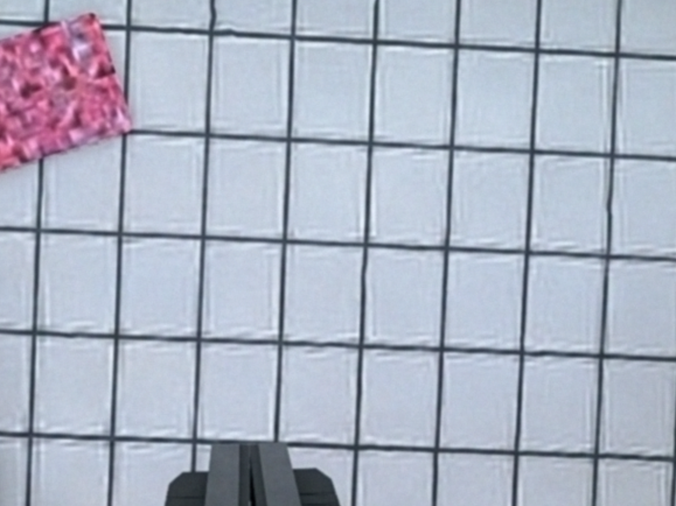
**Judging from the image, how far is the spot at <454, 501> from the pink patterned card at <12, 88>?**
approx. 280 mm

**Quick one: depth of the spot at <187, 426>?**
approx. 383 mm

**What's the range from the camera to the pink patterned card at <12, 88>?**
approx. 374 mm

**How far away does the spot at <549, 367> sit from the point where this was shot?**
approx. 408 mm

